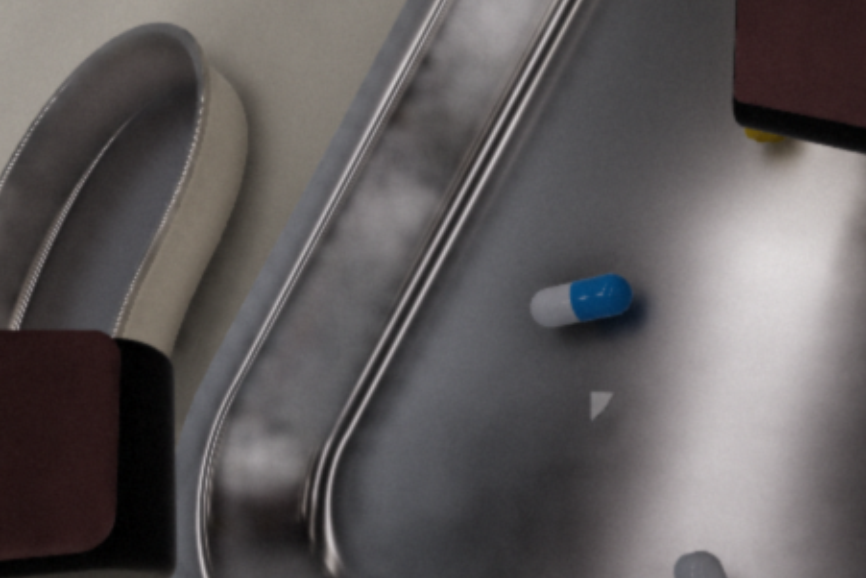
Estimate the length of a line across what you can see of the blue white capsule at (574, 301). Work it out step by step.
Real span ≈ 1.9 cm
Edges: (532, 310), (631, 290)
Span in the image = sqrt((631 - 532)^2 + (310 - 290)^2) = 101 px
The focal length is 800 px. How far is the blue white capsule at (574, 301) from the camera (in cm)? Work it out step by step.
Depth = focal length * real span / span in the image = 800 * 1.9 / 101 = 15.0 cm
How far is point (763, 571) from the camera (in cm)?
11.8
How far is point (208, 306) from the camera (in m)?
0.223
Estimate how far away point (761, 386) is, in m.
0.127
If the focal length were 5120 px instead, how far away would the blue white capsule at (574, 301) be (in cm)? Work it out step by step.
Depth = focal length * real span / span in the image = 5120 * 1.9 / 101 = 96.3 cm
